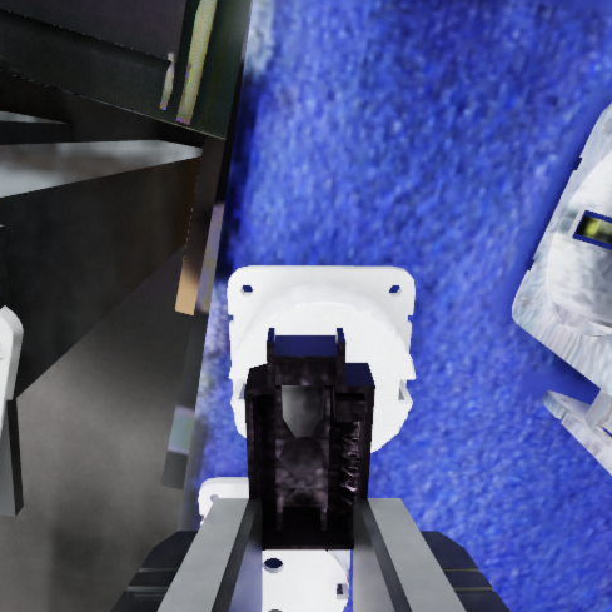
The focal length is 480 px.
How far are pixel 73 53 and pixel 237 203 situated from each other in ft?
0.983

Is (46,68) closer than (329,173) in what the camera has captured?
No

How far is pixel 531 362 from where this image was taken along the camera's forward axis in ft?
0.406

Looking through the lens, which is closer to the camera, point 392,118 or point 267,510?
point 267,510

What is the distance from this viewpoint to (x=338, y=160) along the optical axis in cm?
10.8

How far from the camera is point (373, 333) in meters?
0.101

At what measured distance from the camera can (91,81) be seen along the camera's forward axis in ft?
1.112

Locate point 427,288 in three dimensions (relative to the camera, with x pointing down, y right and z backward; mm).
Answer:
(-4, 29, -117)

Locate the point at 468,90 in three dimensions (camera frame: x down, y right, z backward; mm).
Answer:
(-44, 34, -104)

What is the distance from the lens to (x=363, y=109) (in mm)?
105

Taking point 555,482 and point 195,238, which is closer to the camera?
point 555,482

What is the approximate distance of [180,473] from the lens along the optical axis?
196mm

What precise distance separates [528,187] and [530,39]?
0.029 metres

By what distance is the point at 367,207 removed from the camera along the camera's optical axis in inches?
4.38

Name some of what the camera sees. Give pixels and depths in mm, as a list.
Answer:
- dark tray (140,19): 324 mm
- pale stick (190,85): 336 mm

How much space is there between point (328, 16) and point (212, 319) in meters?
0.069

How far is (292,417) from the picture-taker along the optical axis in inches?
2.68
